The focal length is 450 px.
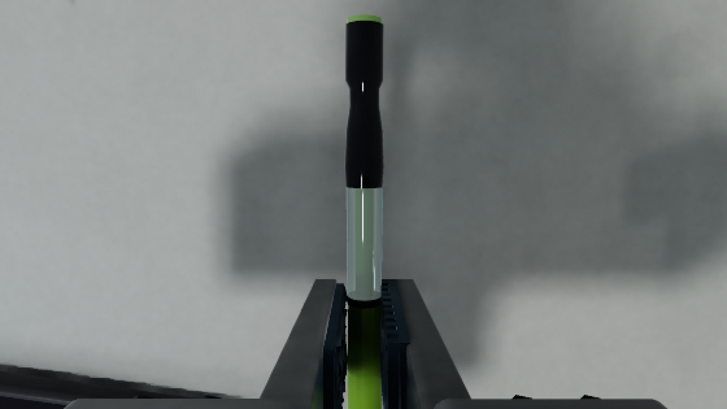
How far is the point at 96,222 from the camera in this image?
0.163m

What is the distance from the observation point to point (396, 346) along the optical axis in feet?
0.268

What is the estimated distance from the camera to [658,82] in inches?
6.13

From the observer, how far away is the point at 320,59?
6.12 inches

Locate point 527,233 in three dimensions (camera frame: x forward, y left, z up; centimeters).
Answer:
(16.2, -5.9, -1.0)

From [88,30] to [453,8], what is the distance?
125mm

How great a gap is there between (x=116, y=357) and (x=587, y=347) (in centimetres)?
17.5

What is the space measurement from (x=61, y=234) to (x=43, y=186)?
0.060 ft

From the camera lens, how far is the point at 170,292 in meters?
0.166

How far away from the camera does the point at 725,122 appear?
157 mm

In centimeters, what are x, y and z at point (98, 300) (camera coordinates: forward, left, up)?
(16.6, 9.8, -3.5)

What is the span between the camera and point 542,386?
0.169m

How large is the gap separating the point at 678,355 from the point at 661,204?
0.187ft

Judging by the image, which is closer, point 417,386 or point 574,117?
point 417,386

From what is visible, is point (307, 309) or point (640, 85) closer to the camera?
point (307, 309)

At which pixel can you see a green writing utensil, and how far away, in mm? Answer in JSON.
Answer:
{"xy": [358, 390], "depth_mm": 115}

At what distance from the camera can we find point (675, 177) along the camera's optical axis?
0.524 ft

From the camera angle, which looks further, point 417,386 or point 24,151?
point 24,151
